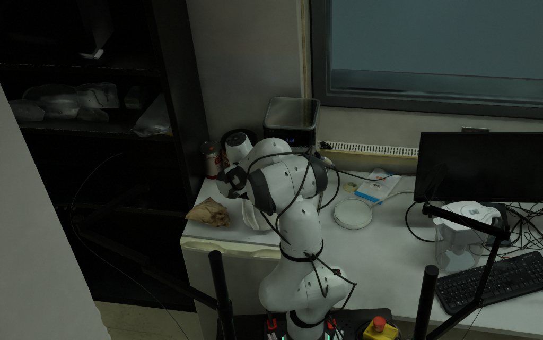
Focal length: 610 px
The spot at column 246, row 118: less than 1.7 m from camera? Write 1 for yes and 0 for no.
0

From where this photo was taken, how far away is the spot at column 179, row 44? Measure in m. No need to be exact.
2.2 m

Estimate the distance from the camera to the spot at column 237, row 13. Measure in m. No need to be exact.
2.3 m

